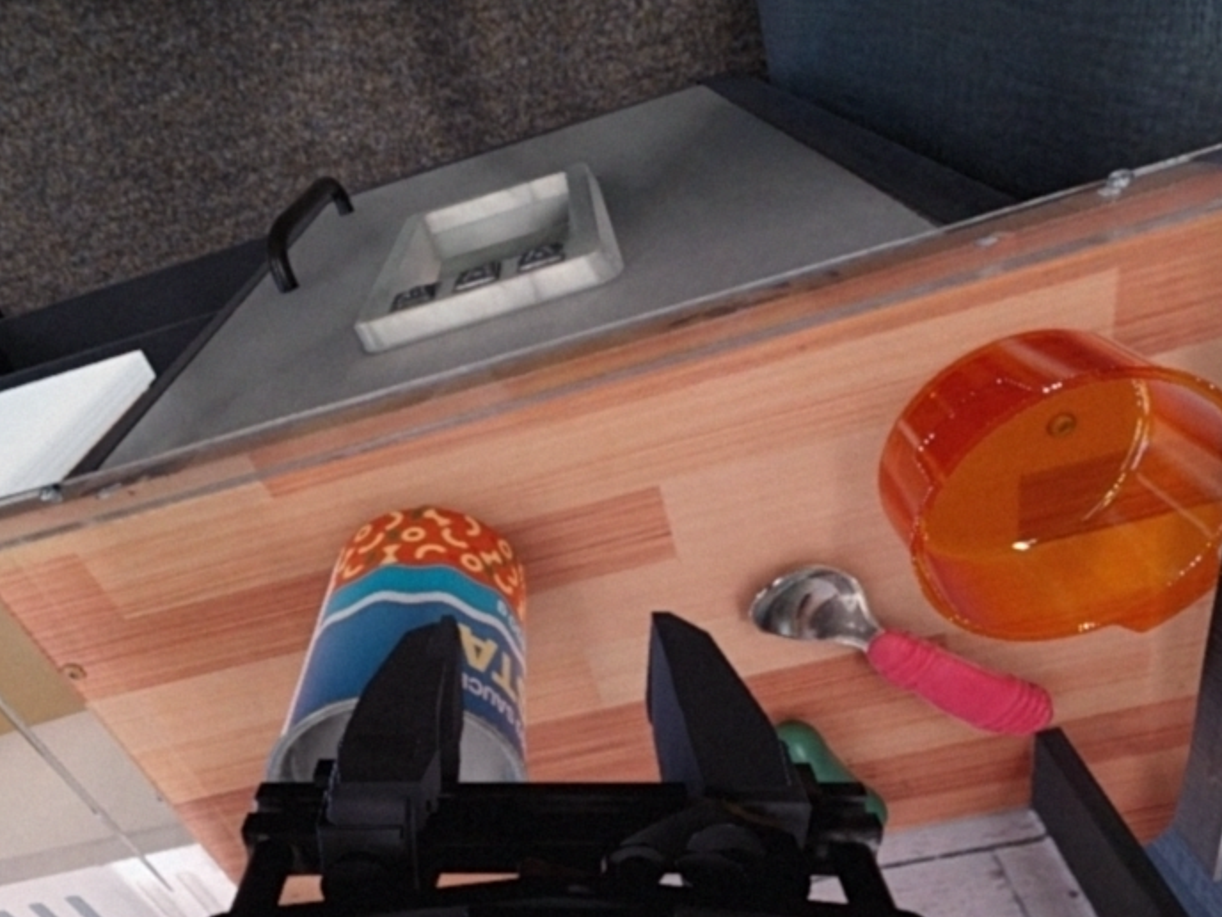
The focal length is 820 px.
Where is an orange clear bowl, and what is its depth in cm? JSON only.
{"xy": [1031, 486], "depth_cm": 25.4}
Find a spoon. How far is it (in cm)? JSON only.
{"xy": [942, 685], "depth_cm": 27.9}
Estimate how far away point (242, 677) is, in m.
0.29
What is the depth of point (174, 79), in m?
0.66
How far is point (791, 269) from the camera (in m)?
0.28
